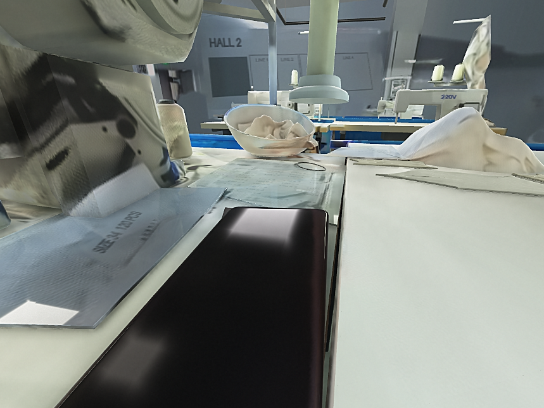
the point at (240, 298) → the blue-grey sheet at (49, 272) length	11.5 centimetres
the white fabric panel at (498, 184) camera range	20.5 centimetres
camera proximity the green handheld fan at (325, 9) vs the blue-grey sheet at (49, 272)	The blue-grey sheet
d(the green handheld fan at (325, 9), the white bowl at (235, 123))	29.9 centimetres
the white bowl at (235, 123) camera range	48.0 centimetres
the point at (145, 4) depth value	15.0 centimetres
